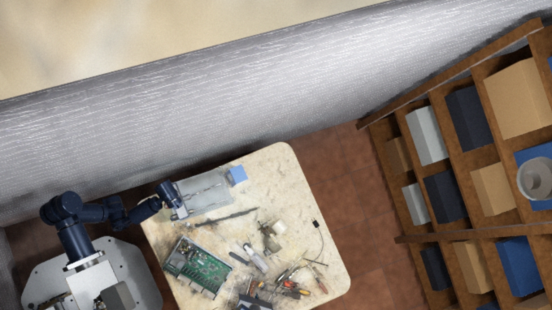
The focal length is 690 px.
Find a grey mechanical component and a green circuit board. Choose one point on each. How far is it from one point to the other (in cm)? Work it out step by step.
Grey mechanical component: pixel (274, 248), depth ≈ 322.5 cm
Green circuit board: pixel (205, 281), depth ≈ 317.3 cm
Difference in the image plane ≈ 34.9 cm
Depth difference = 322.5 - 317.3 = 5.2 cm
Distance = sqrt(difference in the image plane^2 + depth difference^2) = sqrt(34.9^2 + 5.2^2) = 35.3 cm
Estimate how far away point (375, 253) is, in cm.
413.5
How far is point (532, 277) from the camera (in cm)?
320.0
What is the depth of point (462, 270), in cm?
364.8
